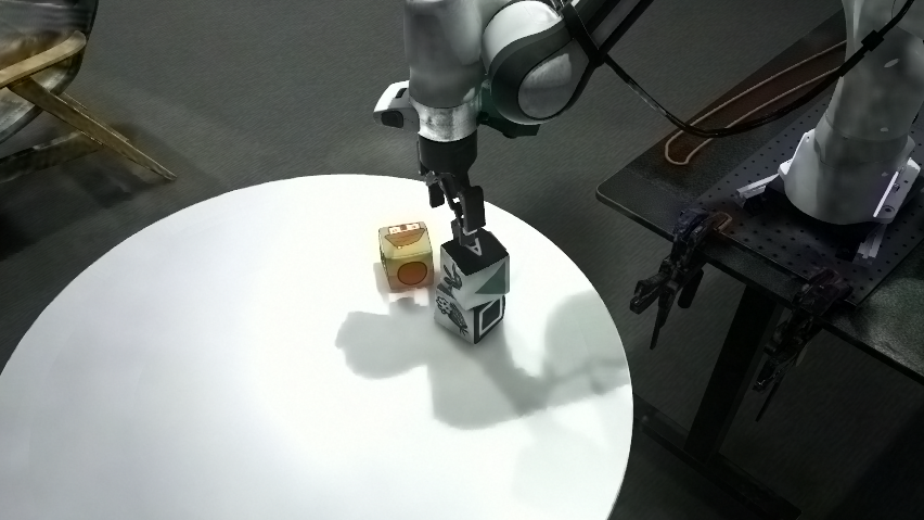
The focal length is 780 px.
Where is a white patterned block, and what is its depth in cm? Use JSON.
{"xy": [480, 322], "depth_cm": 120.0}
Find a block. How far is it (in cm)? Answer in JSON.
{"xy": [466, 274], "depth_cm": 110.5}
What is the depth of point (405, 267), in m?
1.270
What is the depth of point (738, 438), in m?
1.933
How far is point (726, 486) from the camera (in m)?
1.730
